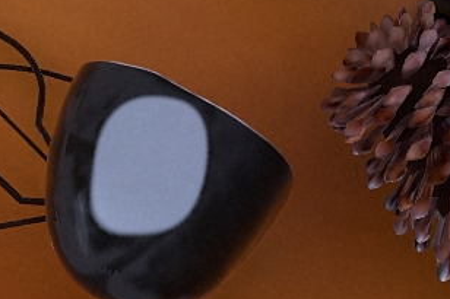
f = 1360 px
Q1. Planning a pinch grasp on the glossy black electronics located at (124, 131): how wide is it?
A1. 72 mm

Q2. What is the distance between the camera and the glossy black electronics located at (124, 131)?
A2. 415 mm

